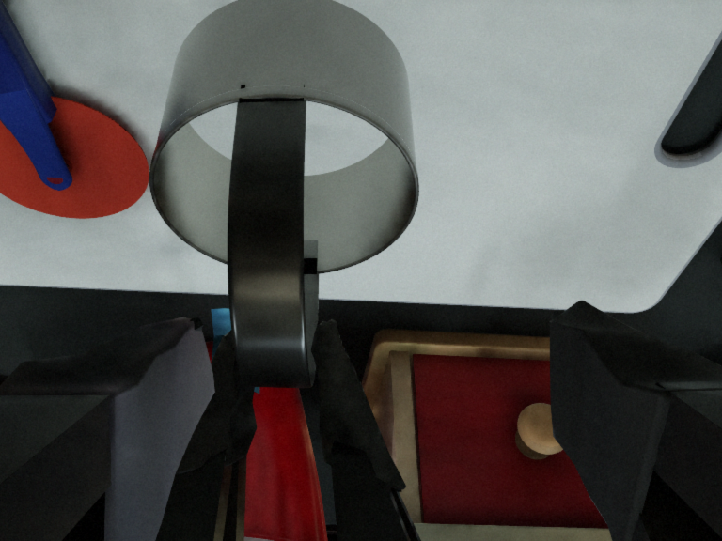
Operator: What distance separates the blue handled utensil @ column 103, row 162 from the camera (centimeters)? Format: JSON
Robot: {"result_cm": 25.1}
Operator: What depth would a depth sensor at the camera report for the metal cylinder @ column 246, row 212 (centimeters)? Format: JSON
Robot: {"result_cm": 11.9}
Operator: How far back from the lens is the surface at column 399, row 89 (centimeters)? Format: JSON
Robot: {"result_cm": 15.2}
Operator: What is the depth value of the surface at column 528, row 499 (centimeters)? Format: JSON
Robot: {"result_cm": 32.5}
